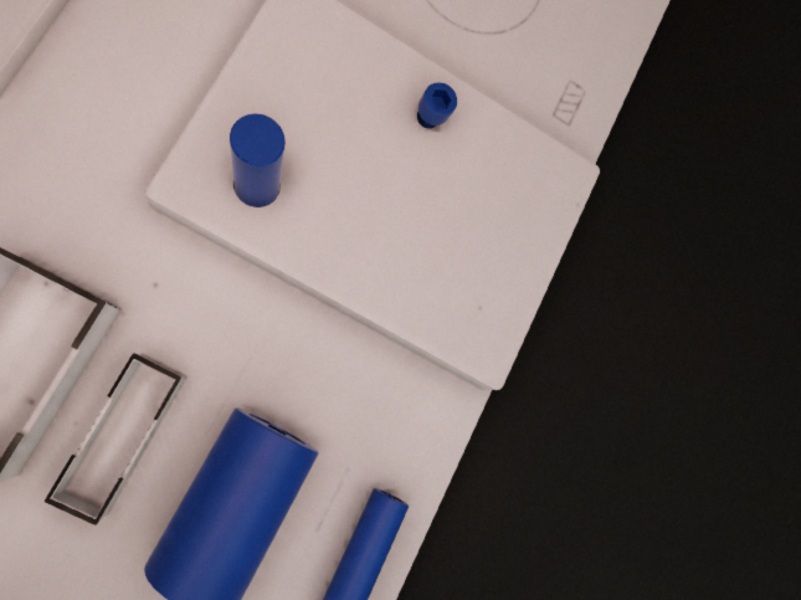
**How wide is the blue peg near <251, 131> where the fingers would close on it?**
1.5 centimetres

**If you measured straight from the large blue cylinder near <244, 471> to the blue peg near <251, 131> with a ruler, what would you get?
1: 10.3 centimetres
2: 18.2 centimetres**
1

